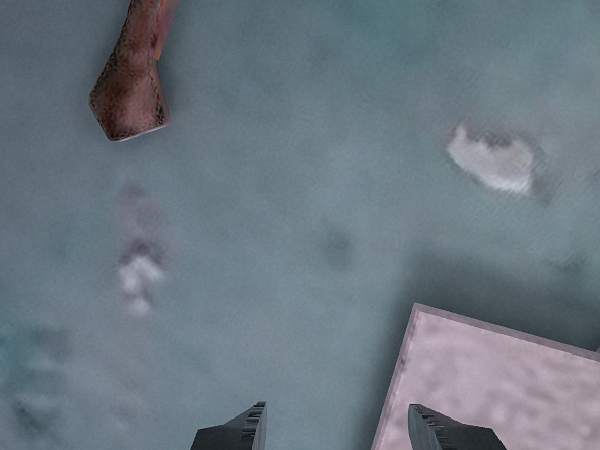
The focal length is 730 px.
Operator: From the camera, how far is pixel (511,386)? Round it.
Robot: around 21 centimetres
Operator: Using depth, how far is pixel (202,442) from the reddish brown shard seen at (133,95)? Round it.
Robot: around 10 centimetres
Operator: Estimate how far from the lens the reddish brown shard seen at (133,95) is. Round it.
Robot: around 20 centimetres
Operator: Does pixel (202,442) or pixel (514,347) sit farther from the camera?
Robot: pixel (514,347)
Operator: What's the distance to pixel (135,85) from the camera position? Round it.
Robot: around 20 centimetres
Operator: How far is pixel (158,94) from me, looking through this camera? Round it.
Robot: around 20 centimetres
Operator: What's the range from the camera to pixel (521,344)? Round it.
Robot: around 21 centimetres
